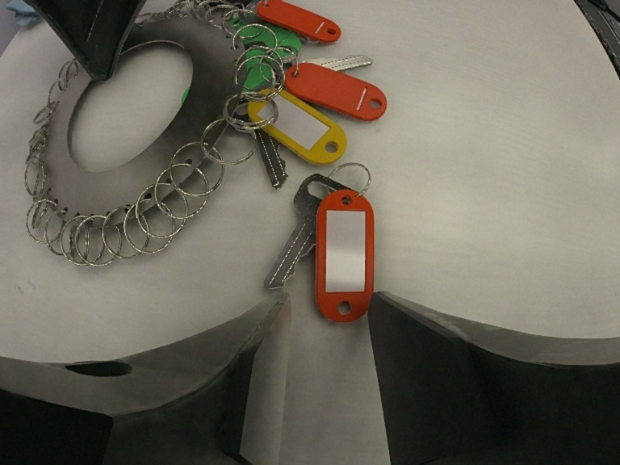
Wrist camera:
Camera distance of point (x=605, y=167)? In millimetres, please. 122 millimetres
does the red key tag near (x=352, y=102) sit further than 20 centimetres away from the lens no
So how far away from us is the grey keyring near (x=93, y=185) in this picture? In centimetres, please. 11.1 centimetres
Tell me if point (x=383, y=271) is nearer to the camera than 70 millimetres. no
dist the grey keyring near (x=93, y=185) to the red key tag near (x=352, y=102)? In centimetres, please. 12.8 centimetres
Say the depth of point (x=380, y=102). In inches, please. 4.8 inches
